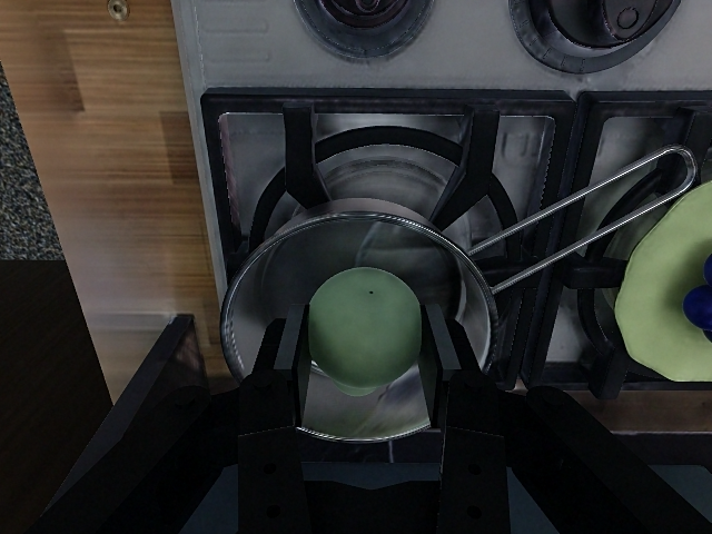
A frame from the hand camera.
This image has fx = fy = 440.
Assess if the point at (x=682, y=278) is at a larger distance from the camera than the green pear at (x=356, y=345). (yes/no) Yes.
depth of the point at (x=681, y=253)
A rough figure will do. 7 inches from the camera.
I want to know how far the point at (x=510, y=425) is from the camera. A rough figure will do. The point at (x=510, y=425) sits about 4 inches away.
